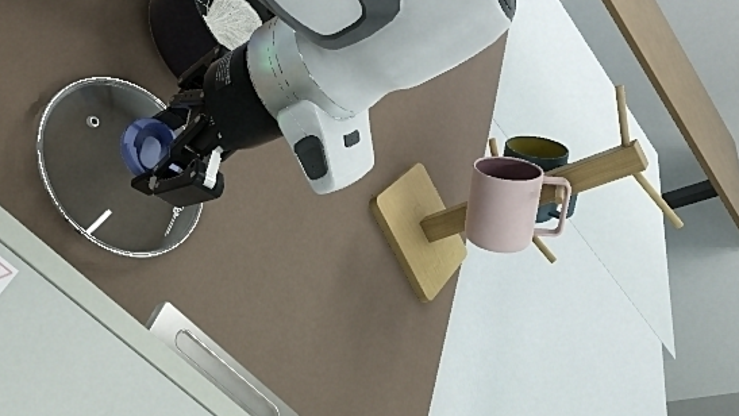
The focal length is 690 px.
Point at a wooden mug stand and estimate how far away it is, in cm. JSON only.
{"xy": [401, 211], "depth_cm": 94.8}
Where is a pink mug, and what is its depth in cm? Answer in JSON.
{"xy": [492, 185], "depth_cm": 80.5}
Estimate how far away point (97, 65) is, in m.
0.665
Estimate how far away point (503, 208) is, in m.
0.809
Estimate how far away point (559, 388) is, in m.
1.161
